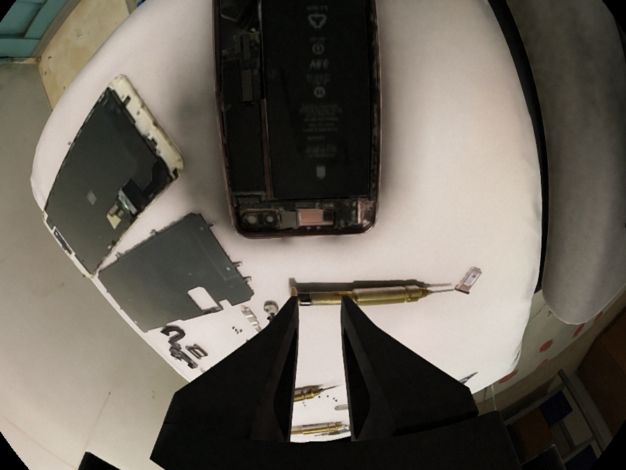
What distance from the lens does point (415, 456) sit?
0.03m

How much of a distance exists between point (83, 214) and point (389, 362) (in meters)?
0.20

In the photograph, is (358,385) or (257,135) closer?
(358,385)

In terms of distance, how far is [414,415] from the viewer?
0.122 ft

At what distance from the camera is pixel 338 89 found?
104 millimetres

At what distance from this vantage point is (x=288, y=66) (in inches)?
3.89

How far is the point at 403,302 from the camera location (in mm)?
155

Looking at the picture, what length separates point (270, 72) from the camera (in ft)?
0.33

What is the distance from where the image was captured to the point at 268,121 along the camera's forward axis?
4.35 inches

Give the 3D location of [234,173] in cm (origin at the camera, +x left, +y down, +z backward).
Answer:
(3.9, -3.1, -12.2)

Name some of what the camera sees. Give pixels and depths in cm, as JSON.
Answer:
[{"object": "brass screwdriver", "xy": [421, 292], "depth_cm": 15.5}, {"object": "dark grey shield plate", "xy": [174, 259], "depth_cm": 14.9}, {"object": "black display panel", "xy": [114, 191], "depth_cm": 12.4}, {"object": "opened phone housing", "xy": [311, 64], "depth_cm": 9.8}]

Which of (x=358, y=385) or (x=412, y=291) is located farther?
(x=412, y=291)

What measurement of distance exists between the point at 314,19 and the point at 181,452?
0.15 m

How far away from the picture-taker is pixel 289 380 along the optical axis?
0.09 m

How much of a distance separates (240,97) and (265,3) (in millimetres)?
50

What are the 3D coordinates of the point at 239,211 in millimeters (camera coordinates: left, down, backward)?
(40, -12, -135)

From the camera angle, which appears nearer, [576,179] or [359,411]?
[359,411]
